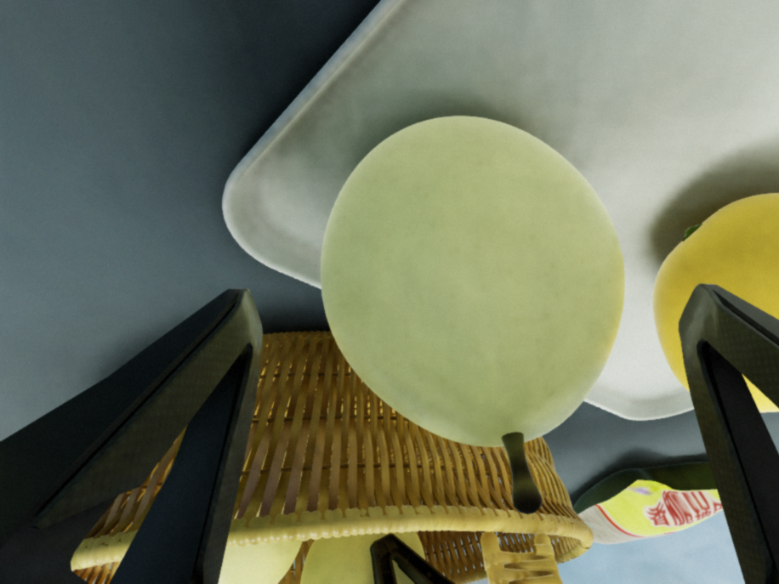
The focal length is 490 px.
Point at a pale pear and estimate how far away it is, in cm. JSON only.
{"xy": [447, 233], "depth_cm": 8.6}
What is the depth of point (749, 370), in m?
0.085
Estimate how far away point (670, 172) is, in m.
0.161
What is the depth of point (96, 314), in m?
0.189
